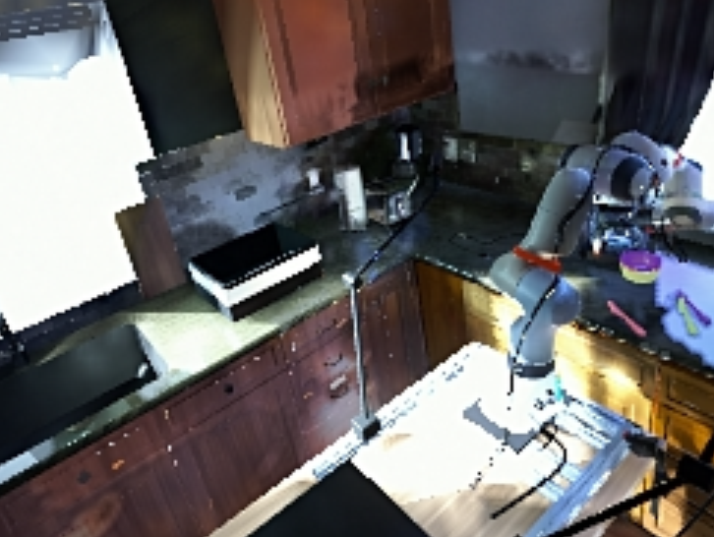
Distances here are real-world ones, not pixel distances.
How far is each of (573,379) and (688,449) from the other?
352mm

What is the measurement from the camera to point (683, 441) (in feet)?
5.016

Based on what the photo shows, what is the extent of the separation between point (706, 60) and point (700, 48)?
4.7cm

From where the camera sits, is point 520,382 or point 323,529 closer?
point 323,529

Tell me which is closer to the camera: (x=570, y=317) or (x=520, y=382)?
(x=570, y=317)

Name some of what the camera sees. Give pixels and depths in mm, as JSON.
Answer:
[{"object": "black curtain", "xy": [665, 51], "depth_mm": 1587}]

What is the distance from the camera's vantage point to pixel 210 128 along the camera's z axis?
2007mm

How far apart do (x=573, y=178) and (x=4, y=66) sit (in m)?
1.690

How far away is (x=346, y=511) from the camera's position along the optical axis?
1.158 m

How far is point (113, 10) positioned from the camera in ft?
5.430

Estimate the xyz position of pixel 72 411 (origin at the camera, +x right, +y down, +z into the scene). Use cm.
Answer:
(-101.7, 49.1, 188.4)

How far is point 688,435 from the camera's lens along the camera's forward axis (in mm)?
1504

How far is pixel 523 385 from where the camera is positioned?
4.380 ft

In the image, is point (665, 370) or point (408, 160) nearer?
point (665, 370)

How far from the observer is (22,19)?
4.948 feet

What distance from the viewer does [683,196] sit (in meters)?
1.396

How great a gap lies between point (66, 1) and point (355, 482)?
164.1 cm

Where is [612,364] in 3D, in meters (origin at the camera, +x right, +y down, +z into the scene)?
(0.769, 0.274, 1.593)
